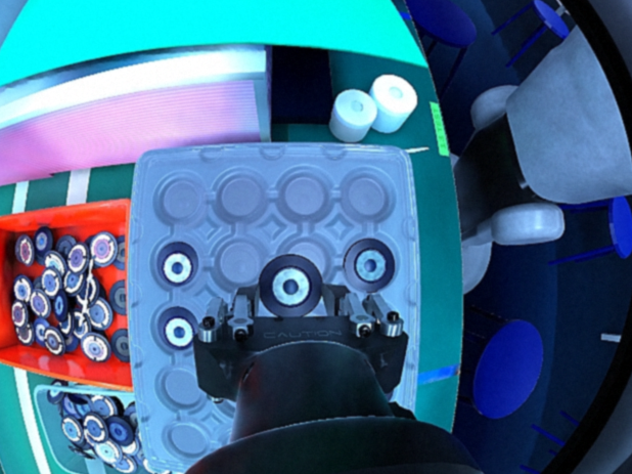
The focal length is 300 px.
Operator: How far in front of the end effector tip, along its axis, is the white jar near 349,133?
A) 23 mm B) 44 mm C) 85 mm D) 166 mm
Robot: D) 166 mm
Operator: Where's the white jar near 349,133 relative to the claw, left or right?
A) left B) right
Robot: B) right
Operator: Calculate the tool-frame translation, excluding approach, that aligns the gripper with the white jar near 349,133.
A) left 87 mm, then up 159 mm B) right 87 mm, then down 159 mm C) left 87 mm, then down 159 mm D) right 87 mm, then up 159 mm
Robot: D) right 87 mm, then up 159 mm
